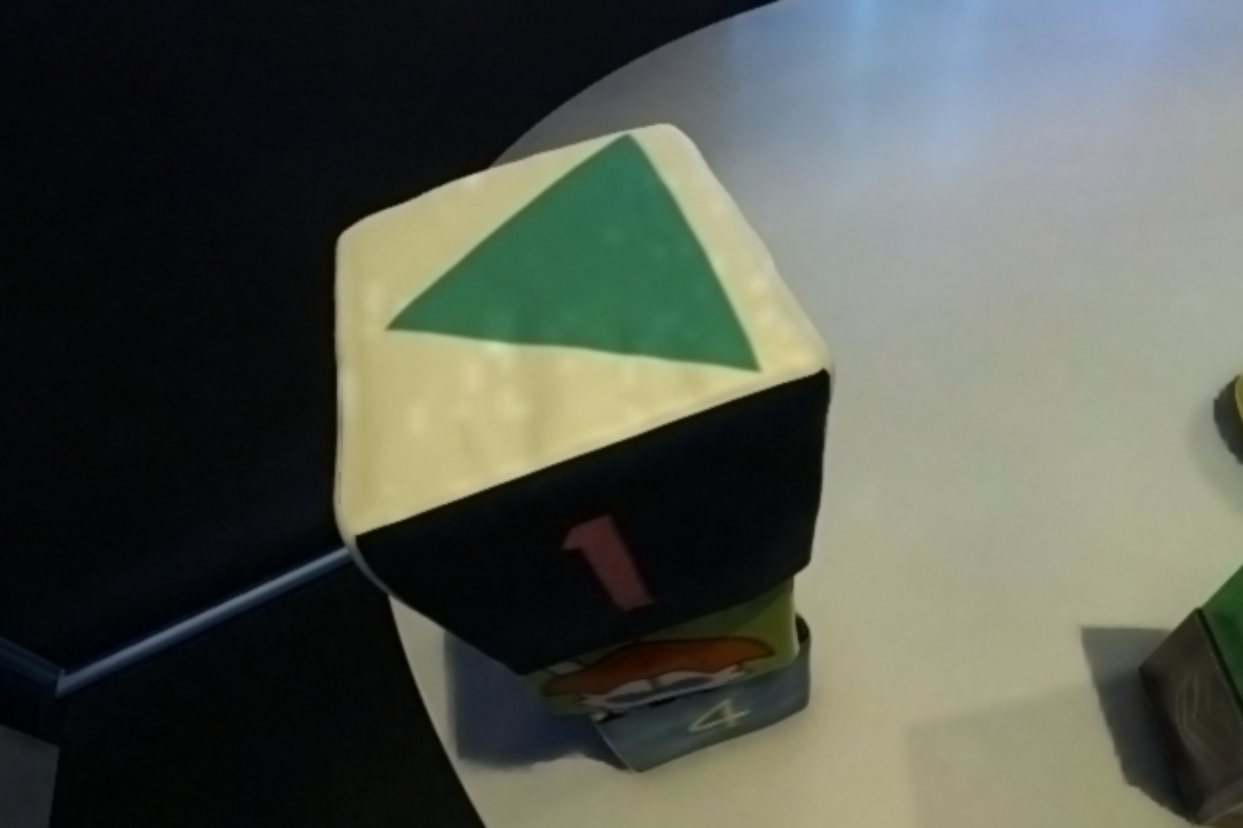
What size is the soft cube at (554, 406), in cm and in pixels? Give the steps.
Real size ≈ 7.7 cm
Edge pixels: (335, 478), (812, 322)
Size in pixels = √((812 − 335)² + (478 − 322)²) = 502 px
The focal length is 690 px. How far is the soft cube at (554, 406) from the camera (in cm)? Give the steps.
Depth = focal length × real size / size in pixels = 690 × 7.7 / 502 = 10.6 cm
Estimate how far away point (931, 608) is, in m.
0.30
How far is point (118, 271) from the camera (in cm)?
82.6
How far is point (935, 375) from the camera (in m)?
0.39
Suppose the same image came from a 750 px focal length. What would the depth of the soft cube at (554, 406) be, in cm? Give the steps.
Depth = focal length × real size / size in pixels = 750 × 7.7 / 502 = 11.5 cm
